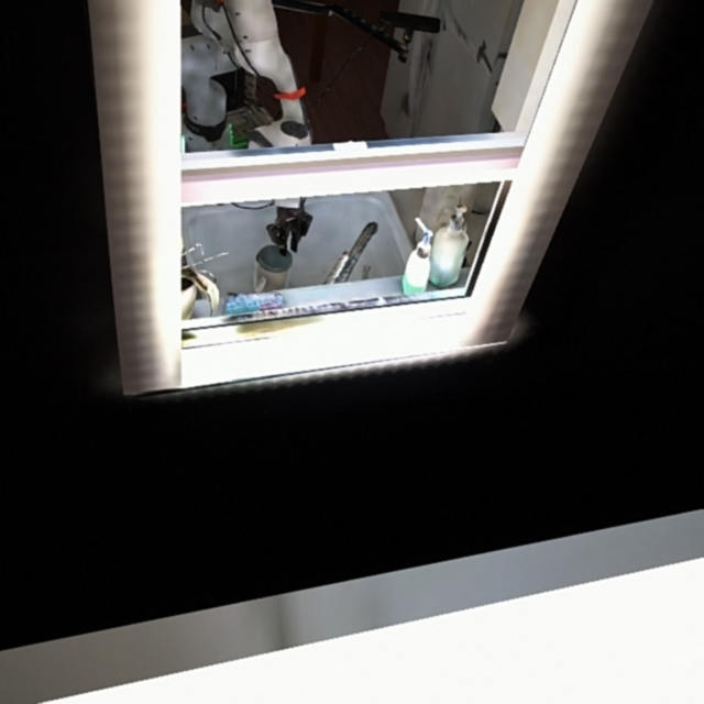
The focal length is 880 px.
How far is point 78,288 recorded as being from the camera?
1460 mm

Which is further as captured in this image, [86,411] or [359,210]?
[359,210]

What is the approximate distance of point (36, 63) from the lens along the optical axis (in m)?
1.139

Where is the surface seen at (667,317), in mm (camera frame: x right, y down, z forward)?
(723, -80, 2015)

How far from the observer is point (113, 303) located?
1.507 metres

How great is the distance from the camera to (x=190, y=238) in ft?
7.743

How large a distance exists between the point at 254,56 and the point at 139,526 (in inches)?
45.30

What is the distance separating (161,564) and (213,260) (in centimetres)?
84.2

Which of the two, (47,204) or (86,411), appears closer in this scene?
(47,204)

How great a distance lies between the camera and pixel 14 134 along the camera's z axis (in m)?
1.210

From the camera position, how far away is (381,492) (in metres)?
2.313

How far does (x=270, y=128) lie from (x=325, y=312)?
63.4 centimetres

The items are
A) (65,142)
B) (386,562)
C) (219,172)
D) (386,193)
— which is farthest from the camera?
(386,562)

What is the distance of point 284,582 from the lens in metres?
2.605

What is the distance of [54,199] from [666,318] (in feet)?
4.499

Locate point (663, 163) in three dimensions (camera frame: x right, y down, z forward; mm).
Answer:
(572, -346, 1610)

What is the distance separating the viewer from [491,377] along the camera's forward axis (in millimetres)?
2011

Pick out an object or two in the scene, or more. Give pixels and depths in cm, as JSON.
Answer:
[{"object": "orchid", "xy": [205, 287], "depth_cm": 170.1}, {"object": "light green soap pump bottle", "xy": [450, 252], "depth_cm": 184.5}, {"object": "blue-green cup", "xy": [275, 260], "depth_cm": 238.9}]
